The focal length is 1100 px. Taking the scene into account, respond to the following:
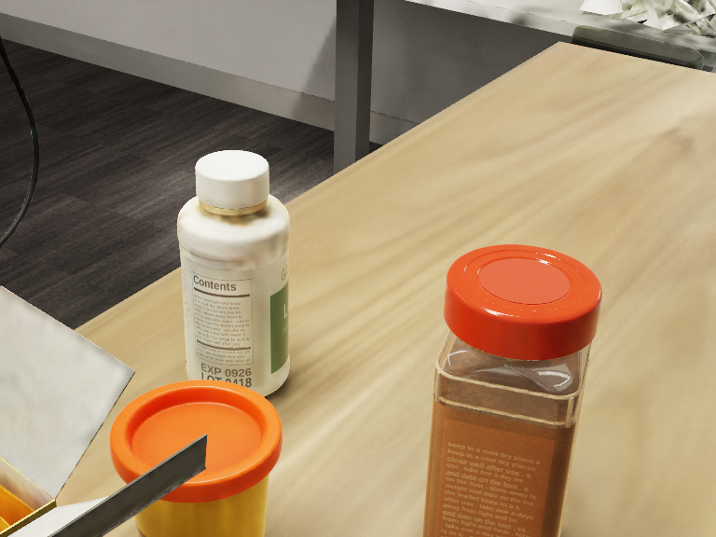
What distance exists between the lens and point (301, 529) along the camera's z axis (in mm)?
373

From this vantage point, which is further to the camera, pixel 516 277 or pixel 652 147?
pixel 652 147

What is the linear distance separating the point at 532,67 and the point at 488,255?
0.502 metres

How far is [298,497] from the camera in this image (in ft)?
1.270

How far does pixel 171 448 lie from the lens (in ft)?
1.084

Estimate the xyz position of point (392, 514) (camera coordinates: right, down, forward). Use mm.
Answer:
(12, 85, 381)

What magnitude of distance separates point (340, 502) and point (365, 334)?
11.0 cm

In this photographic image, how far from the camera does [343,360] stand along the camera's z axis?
463 mm

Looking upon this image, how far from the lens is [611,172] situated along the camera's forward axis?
0.640m

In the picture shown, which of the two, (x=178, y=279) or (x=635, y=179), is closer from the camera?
(x=178, y=279)

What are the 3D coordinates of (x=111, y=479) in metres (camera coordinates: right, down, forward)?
(-0.088, 0.076, 0.392)

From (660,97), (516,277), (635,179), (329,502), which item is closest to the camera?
(516,277)

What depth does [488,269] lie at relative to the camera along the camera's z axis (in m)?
0.319

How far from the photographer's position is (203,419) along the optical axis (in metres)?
0.343

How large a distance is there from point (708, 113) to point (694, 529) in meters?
0.416

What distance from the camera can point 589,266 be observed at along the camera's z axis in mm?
540

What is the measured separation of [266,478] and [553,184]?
1.114 feet
